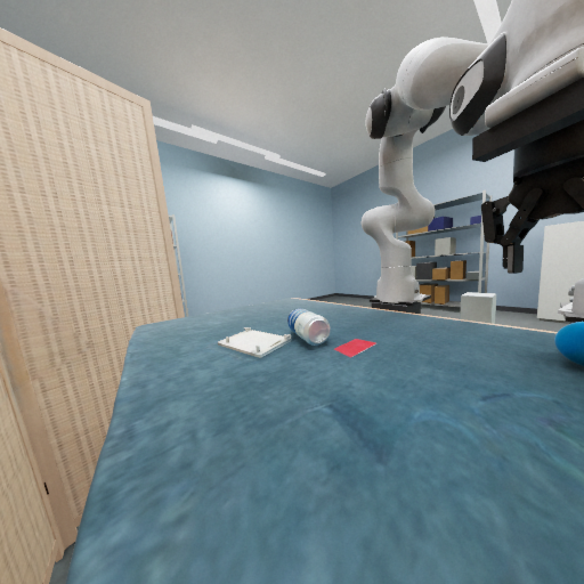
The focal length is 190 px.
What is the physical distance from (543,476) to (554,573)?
6.8cm

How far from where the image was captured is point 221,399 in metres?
0.262

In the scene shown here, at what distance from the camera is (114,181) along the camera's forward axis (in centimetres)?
72.4

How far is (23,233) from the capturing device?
580mm

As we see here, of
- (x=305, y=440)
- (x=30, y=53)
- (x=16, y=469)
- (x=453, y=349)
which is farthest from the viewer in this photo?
(x=30, y=53)

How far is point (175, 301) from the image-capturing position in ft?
2.946

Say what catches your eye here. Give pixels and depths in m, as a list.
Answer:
- white rectangular plate (248, 345): 0.432 m

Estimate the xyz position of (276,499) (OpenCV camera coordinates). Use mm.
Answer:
(-11, 154, 145)

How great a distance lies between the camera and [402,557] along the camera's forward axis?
112 millimetres

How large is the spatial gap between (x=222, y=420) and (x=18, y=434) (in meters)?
0.841

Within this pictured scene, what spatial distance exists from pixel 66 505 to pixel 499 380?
129.3cm

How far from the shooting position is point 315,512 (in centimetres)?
13.5

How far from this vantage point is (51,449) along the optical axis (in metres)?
0.641

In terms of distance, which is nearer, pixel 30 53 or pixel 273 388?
pixel 273 388

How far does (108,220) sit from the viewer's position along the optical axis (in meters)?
0.718

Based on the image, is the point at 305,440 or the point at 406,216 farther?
the point at 406,216

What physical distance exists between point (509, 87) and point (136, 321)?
1.124 metres

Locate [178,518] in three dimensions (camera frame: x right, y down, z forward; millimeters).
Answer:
(-80, 160, 137)
